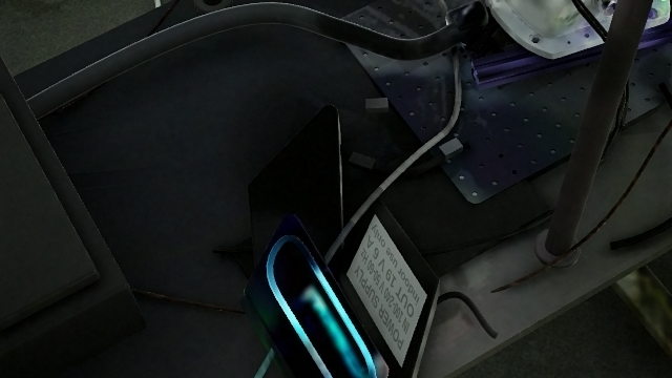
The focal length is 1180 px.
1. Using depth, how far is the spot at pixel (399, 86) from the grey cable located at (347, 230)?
0.7 feet.
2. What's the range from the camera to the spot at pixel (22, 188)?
3.9 feet.
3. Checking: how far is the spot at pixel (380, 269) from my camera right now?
3.9 feet.
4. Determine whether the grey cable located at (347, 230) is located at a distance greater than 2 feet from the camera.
Yes.
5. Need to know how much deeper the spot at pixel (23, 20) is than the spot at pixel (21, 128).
4.0 feet.
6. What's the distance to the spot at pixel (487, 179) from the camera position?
4.2 feet.
